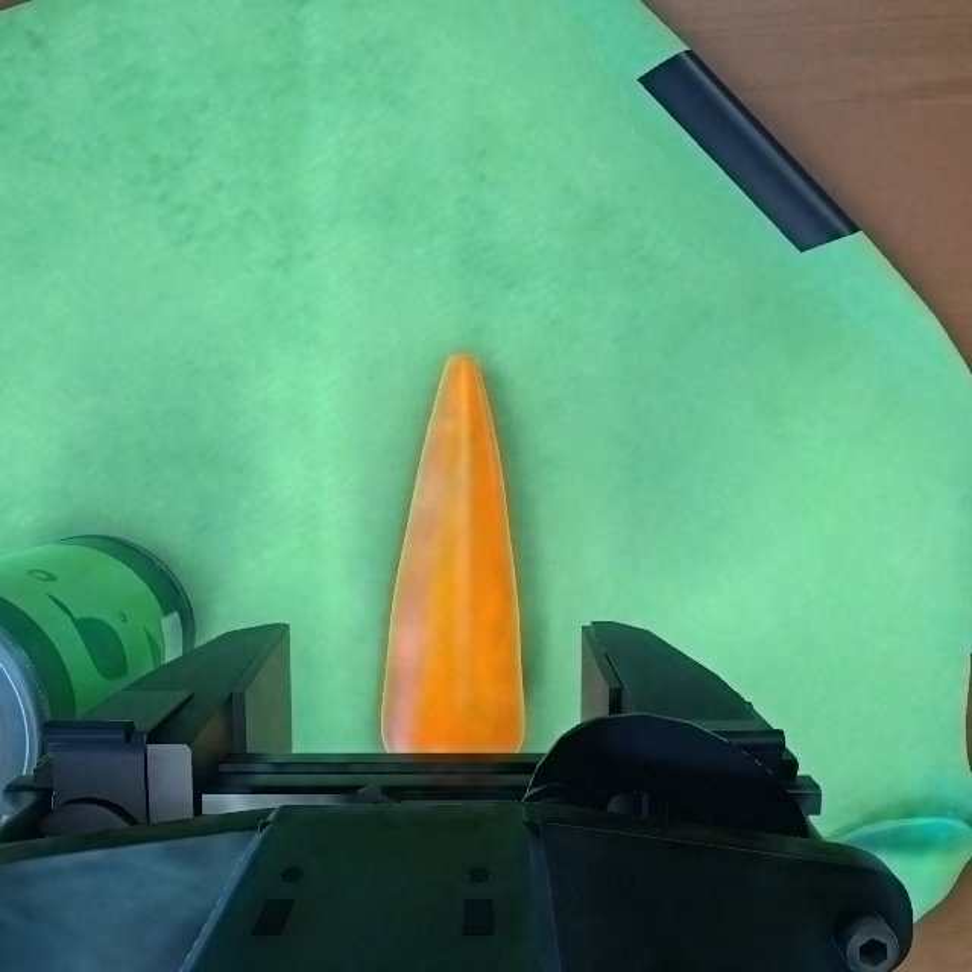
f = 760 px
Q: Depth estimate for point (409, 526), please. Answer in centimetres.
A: Around 15.7 cm.
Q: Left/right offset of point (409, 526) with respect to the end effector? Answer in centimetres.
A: 0.7 cm left.
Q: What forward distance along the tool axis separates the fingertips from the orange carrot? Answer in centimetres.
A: Around 1.1 cm.
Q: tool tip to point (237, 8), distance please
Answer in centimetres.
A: Around 14.8 cm.
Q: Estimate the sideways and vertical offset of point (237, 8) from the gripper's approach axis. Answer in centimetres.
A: 4.5 cm left, 13.6 cm up.
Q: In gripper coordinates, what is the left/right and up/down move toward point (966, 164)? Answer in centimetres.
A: 11.5 cm right, 10.4 cm up.
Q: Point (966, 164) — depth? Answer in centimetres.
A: Around 16.8 cm.
